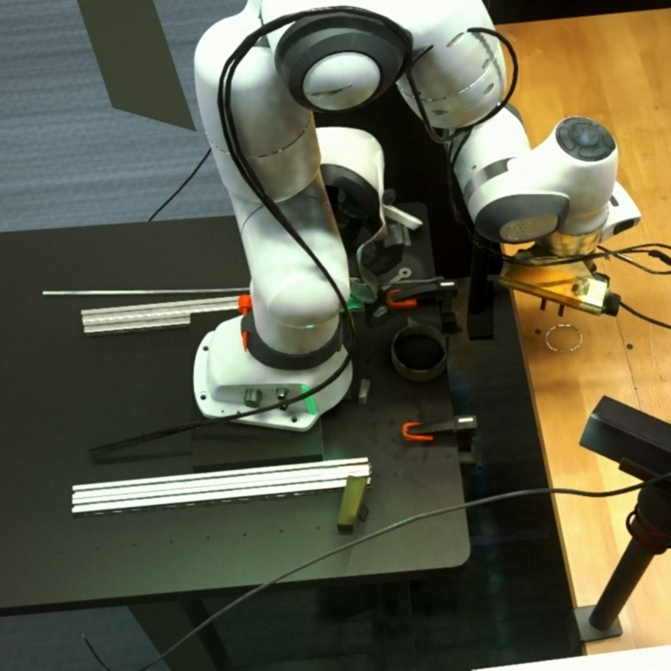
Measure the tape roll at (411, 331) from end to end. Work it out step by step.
Physical size ≈ 8.7 cm
Opposite edges: (393, 339), (446, 365)
Size in pixels = √((446 − 393)² + (365 − 339)²) = 59 px
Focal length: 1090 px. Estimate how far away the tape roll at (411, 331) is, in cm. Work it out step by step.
Distance from the camera = focal length × physical size / size in pixels = 1090 × 8.7 / 59 = 160.7 cm
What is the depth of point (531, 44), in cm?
191.4
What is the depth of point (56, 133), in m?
3.022
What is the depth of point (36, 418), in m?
1.595
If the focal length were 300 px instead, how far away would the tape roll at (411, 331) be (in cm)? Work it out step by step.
Distance from the camera = focal length × physical size / size in pixels = 300 × 8.7 / 59 = 44.2 cm
